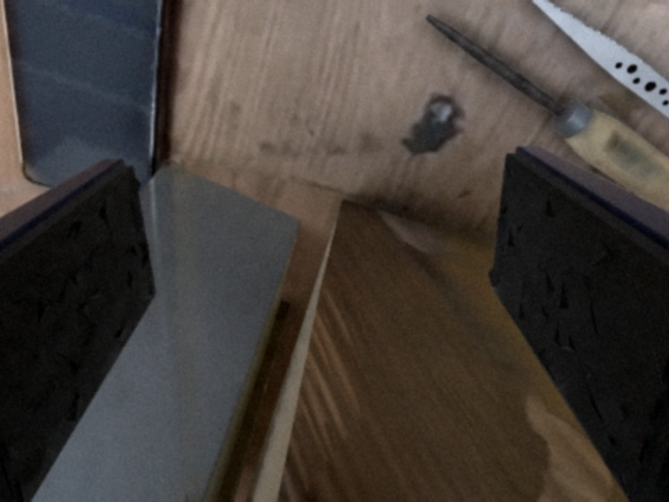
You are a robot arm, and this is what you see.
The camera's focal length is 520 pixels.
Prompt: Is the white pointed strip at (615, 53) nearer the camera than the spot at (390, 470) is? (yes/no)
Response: no

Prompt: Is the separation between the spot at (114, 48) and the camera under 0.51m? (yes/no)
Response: yes

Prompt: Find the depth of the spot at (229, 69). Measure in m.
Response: 0.257

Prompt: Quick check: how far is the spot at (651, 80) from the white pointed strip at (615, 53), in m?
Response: 0.021

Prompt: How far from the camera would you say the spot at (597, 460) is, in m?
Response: 0.152

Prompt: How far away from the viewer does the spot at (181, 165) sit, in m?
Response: 0.296

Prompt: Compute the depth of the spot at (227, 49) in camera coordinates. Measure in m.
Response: 0.251

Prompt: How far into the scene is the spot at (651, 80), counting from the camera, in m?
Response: 0.229

